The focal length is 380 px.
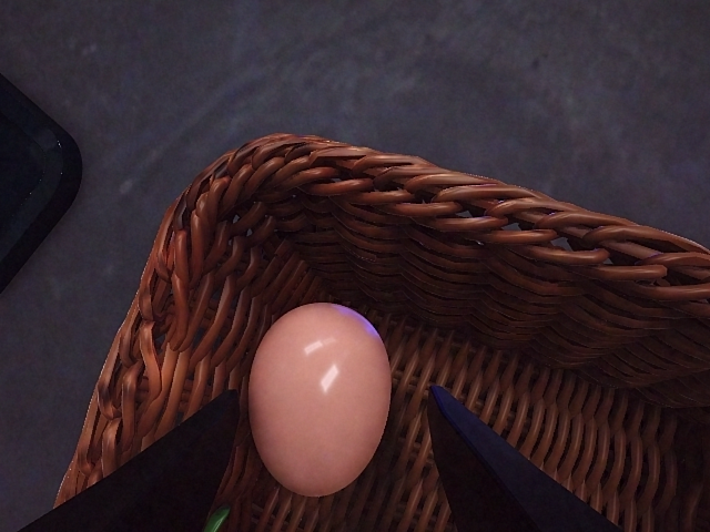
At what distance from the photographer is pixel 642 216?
14.1 cm

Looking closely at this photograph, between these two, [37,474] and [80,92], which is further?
[80,92]

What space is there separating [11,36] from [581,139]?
0.29 metres

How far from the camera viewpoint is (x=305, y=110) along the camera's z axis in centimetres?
16.9

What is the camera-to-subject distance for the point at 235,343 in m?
0.12

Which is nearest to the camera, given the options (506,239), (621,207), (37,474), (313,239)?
(506,239)

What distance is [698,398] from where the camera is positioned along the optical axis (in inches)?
4.17

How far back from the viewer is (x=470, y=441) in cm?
7.9

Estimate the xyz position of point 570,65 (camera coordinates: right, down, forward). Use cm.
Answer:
(8.8, -8.2, 15.3)

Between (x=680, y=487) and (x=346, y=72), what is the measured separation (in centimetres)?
19.5

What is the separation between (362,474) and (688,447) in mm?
105

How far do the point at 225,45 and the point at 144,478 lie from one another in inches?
7.26

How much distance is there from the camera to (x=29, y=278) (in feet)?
0.59

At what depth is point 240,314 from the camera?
0.11m

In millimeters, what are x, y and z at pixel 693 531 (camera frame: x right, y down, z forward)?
(100, 78, 111)

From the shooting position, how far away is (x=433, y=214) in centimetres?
8.8

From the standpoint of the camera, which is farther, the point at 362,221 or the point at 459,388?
the point at 459,388

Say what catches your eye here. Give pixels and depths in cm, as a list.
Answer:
- pinkish brown egg (294, 421): 9.5 cm
